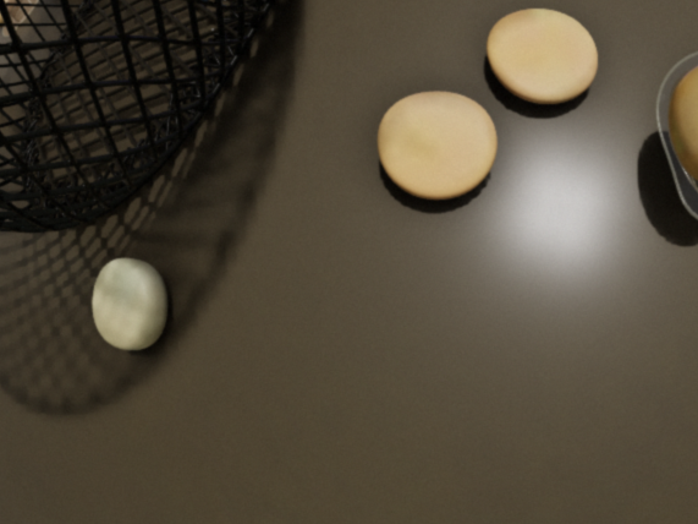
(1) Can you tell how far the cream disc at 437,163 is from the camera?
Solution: approx. 7.8 cm
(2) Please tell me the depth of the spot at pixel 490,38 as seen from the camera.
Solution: approx. 7.9 cm
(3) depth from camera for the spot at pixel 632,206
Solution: approx. 7.2 cm
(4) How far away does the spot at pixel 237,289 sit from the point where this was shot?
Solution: approx. 9.5 cm
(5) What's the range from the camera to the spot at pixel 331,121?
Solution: approx. 9.5 cm
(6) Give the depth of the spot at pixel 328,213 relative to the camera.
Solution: approx. 9.1 cm
